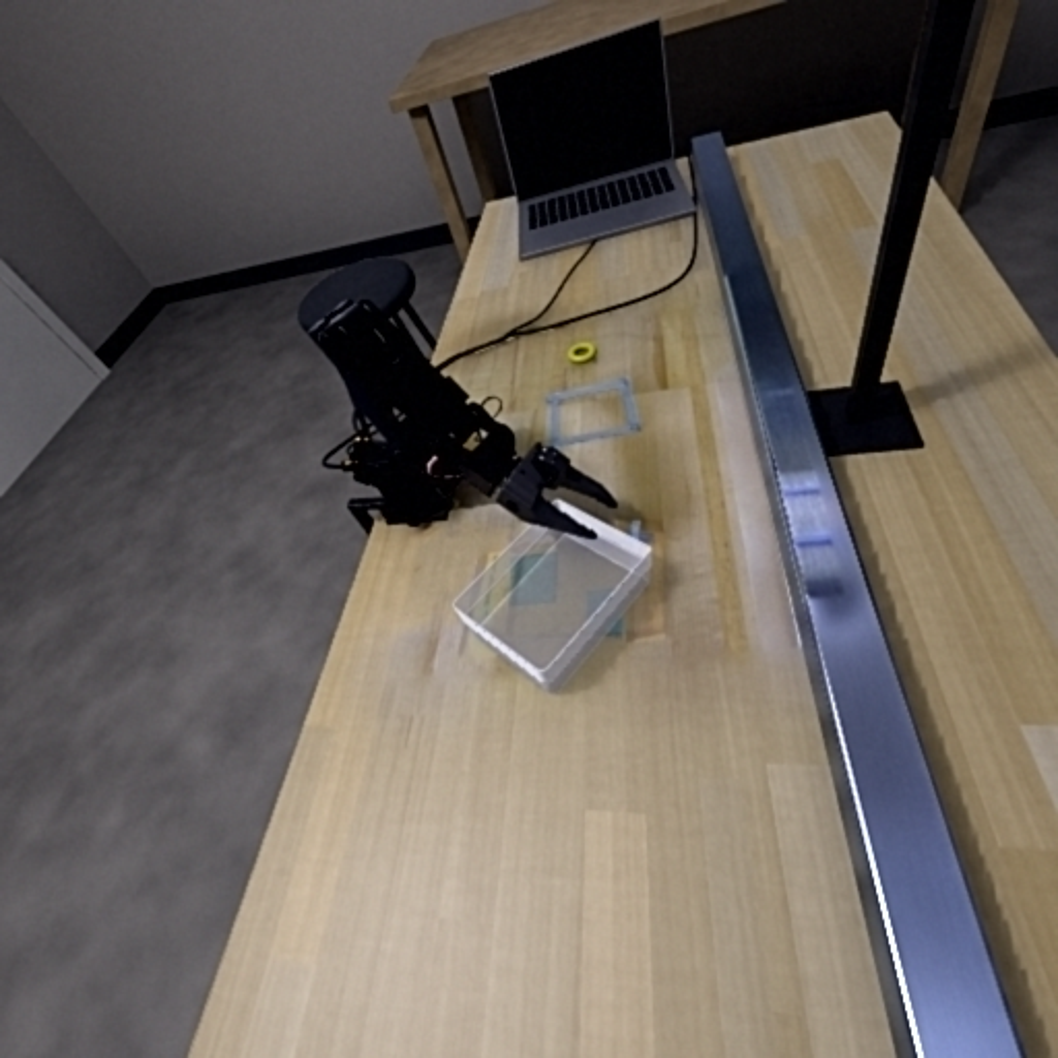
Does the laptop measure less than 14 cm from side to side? No.
